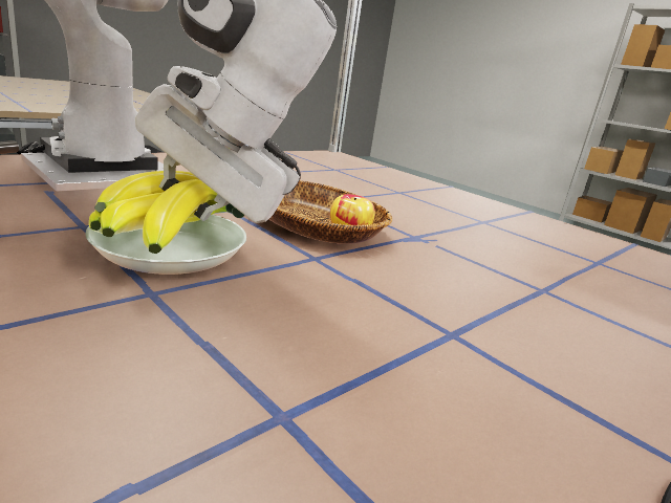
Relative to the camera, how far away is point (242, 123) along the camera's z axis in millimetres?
525

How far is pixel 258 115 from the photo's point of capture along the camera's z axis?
525mm

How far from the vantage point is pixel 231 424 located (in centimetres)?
36.0

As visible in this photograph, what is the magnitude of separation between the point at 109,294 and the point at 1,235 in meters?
0.229

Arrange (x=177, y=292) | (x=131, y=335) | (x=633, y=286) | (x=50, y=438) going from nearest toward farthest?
1. (x=50, y=438)
2. (x=131, y=335)
3. (x=177, y=292)
4. (x=633, y=286)

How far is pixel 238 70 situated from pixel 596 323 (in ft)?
1.808

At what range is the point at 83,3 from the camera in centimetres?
80.7

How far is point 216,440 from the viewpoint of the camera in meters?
0.344

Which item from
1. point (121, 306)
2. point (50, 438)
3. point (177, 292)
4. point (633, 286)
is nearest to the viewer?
point (50, 438)

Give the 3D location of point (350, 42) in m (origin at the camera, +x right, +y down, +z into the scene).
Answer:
(0.048, -0.665, 1.487)

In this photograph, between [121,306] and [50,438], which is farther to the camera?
[121,306]

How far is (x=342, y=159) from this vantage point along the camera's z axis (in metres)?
1.498

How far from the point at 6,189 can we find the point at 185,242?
1.224ft

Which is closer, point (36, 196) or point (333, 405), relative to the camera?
point (333, 405)

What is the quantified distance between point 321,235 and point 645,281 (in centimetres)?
56.7

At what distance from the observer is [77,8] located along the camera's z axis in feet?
2.651

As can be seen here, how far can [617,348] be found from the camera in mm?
564

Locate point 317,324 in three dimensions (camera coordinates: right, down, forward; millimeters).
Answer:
(-20, 81, 519)

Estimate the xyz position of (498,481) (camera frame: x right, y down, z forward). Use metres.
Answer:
(0.120, 0.170, 0.345)

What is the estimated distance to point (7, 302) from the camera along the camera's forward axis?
47.4 cm

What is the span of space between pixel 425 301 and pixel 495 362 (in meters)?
0.137

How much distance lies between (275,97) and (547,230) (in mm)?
755
